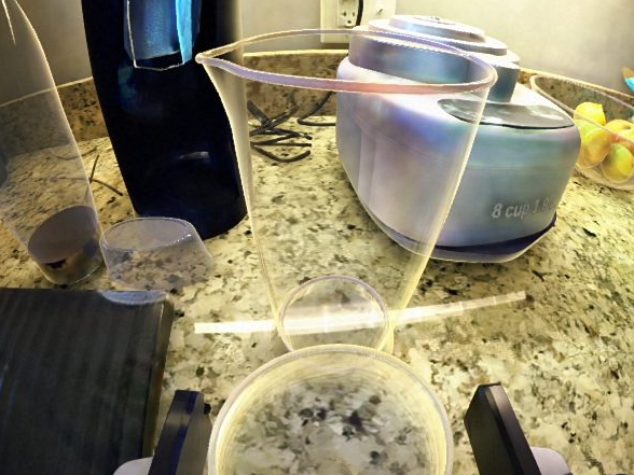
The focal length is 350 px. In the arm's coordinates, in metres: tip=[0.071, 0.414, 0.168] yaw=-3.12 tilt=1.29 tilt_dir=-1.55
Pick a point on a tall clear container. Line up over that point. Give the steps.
Tall clear container: pixel (344, 209)
Where the gripper would land: (329, 444)
Offset right in the image ≈ 0.001 m
Offset up in the image ≈ 0.029 m
Image right, in the arm's axes = (cos(yaw), sin(yaw)) = (cos(-3.12), sin(-3.12)) = (-1.000, -0.022)
Image up, in the arm's axes = (-sin(yaw), cos(yaw)) = (0.022, -1.000)
Move = offset right · image right + offset up · image up = 0.001 · (-1.000, -0.022) + 0.029 · (0.022, -1.000) = (0.000, -0.029) m
New position = tip + move = (0.071, 0.414) + (0.000, -0.029) = (0.071, 0.385) m
Length of the move = √(0.000² + (-0.029)²) = 0.029 m
Already lined up (within 0.02 m)? 0.029 ≥ 0.02, so no
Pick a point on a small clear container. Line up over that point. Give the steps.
Small clear container: pixel (135, 255)
Where the gripper would land: (329, 444)
Offset right in the image ≈ -0.141 m
Offset up in the image ≈ 0.115 m
Image right, in the arm's axes = (cos(yaw), sin(yaw)) = (cos(-3.12), sin(-3.12)) = (-1.000, -0.022)
Image up, in the arm's axes = (-sin(yaw), cos(yaw)) = (0.022, -1.000)
Move = offset right · image right + offset up · image up = -0.141 · (-1.000, -0.022) + 0.115 · (0.022, -1.000) = (0.144, -0.112) m
New position = tip + move = (0.071, 0.414) + (0.144, -0.112) = (0.215, 0.302) m
Length of the move = √(0.144² + (-0.112)²) = 0.182 m
Already lined up (within 0.02 m)? 0.182 ≥ 0.02, so no
